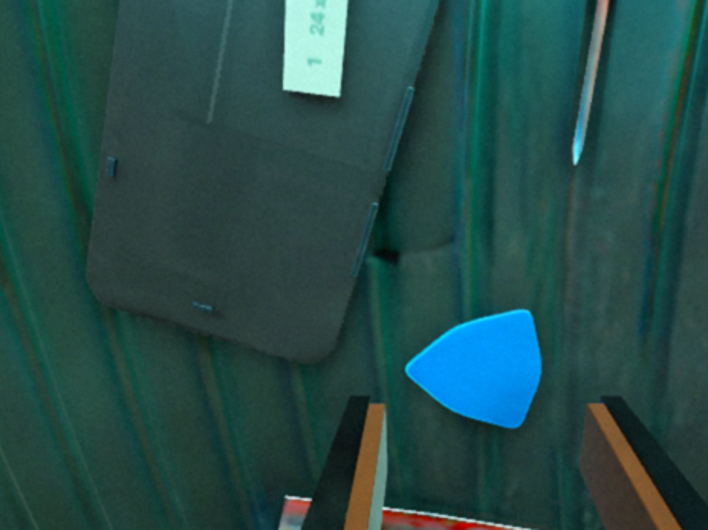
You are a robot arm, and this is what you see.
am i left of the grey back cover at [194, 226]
no

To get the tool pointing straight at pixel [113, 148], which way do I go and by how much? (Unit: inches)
Go 2.9 inches left and 2.0 inches up.

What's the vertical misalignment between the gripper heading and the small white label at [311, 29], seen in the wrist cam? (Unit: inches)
About 2.9 inches up.

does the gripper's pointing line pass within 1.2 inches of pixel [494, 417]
yes

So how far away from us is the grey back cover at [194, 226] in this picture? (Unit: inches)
Close to 4.2 inches.

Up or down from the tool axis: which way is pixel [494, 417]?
Move the gripper down.

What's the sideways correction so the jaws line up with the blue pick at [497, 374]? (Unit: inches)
0.2 inches right or so.

